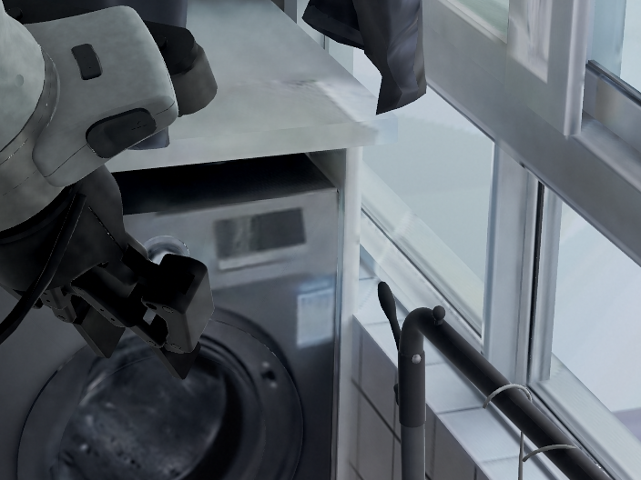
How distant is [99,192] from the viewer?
3.064 feet

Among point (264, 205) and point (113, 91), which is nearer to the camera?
point (113, 91)

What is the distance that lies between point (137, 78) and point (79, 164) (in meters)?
0.046

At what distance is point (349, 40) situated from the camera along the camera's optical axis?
7.640ft

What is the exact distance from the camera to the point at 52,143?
87.0cm

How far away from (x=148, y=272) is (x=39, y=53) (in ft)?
0.448

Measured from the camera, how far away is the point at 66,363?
9.907 feet

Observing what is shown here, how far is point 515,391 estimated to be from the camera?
164.6cm

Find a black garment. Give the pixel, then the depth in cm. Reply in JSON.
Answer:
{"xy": [341, 14], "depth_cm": 232.2}

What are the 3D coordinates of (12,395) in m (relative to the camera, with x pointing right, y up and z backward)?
(-0.462, -0.234, -3.020)

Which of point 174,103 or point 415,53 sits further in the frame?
point 415,53

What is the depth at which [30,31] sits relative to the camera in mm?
908

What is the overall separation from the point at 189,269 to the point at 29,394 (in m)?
2.112

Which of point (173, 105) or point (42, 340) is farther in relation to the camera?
point (42, 340)

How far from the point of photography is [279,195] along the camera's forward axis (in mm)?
3040

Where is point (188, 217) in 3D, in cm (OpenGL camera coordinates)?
(-19.7, 3.3, -300.1)

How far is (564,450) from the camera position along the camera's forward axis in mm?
1548

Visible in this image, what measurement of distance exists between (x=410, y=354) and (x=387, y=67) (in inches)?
18.74
